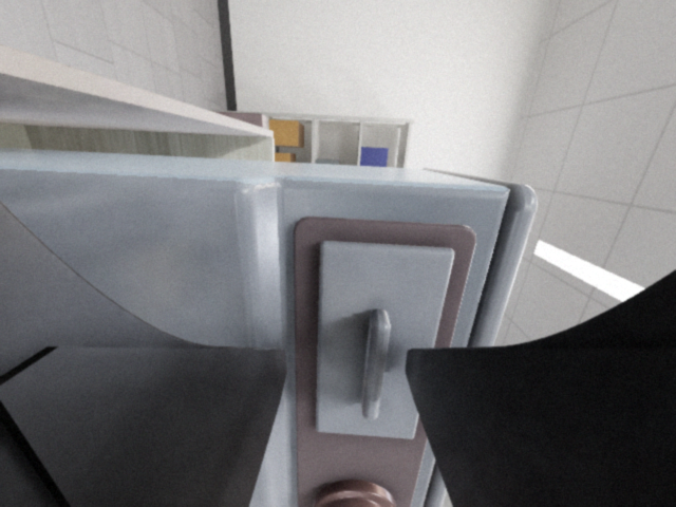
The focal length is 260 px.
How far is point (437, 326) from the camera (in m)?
0.106
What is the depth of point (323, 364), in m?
0.115
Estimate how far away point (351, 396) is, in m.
0.121
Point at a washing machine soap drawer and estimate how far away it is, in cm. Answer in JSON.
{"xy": [391, 288], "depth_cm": 10.0}
